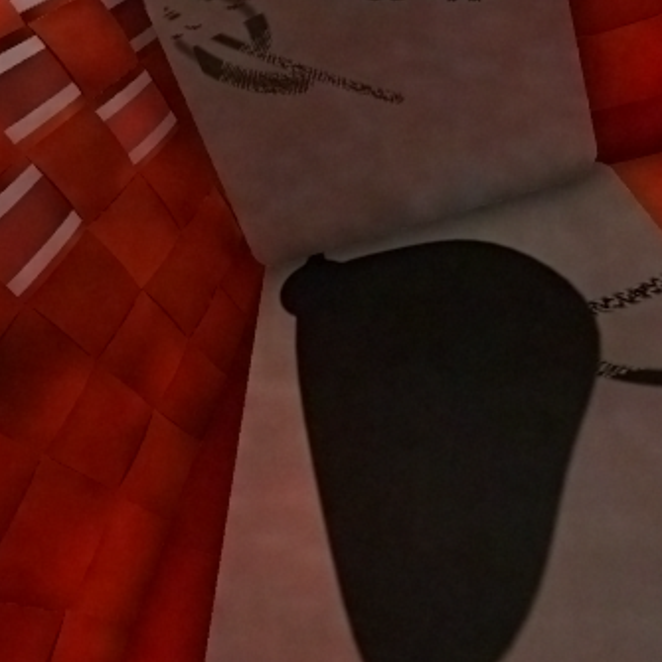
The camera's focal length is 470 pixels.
(1) What's farther from the viewpoint: the spot at pixel [6, 364] or the spot at pixel [165, 374]? Use a full sentence.
Solution: Of the spot at pixel [6, 364] and the spot at pixel [165, 374], the one farther from the camera is the spot at pixel [165, 374].
(2) From the camera, how far is the spot at pixel [267, 28]? Tell me briefly.
Solution: The spot at pixel [267, 28] sits 69 millimeters from the camera.
(3) If I'm looking through this camera, how far away is the spot at pixel [564, 91]? Use a full sentence.
Solution: The distance from the camera to the spot at pixel [564, 91] is 77 millimeters.
